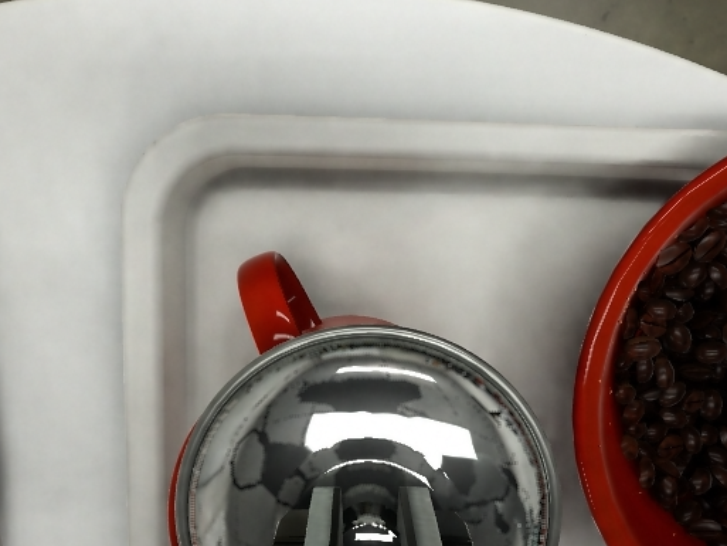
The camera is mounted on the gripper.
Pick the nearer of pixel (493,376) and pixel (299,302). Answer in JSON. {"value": "pixel (493,376)"}
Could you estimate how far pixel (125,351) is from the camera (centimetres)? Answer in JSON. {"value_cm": 23.1}
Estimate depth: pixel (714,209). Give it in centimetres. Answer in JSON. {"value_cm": 22.0}
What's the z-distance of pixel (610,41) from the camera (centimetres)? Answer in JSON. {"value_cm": 25.1}
